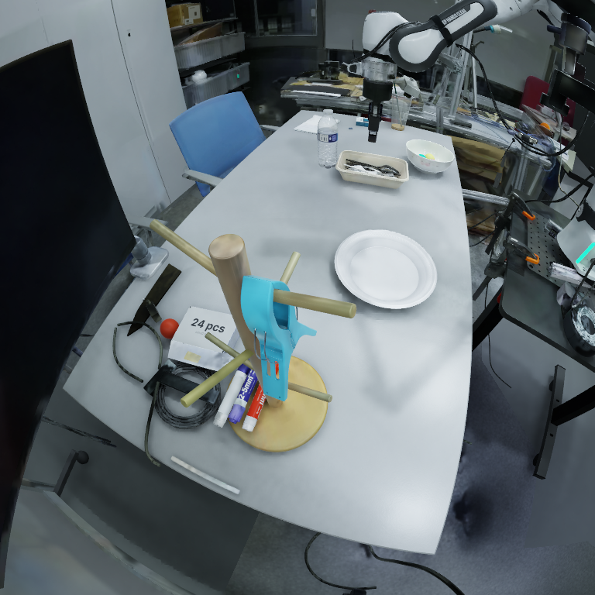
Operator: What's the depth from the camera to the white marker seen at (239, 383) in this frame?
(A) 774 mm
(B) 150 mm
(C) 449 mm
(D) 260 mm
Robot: C
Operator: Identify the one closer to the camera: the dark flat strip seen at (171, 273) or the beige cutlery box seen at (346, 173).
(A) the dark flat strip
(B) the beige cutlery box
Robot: A
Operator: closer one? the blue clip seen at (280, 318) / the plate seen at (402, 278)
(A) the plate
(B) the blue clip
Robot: B
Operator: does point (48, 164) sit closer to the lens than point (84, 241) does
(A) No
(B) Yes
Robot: B
